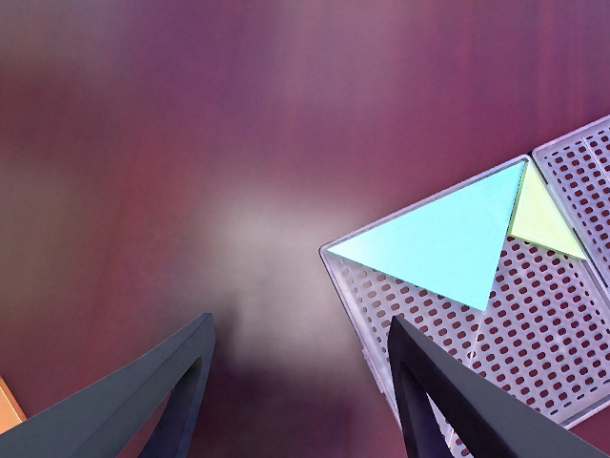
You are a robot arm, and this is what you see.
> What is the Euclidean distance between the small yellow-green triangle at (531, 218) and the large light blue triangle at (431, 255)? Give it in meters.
0.068 metres.
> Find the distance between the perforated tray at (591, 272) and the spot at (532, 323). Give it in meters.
0.049 metres.
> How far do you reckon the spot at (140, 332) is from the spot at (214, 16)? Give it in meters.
0.201 metres.
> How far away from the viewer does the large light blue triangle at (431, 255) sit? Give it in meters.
0.181 metres.
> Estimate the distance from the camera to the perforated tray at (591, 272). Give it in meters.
0.189 metres.
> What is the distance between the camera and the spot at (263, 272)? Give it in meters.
0.176 metres.
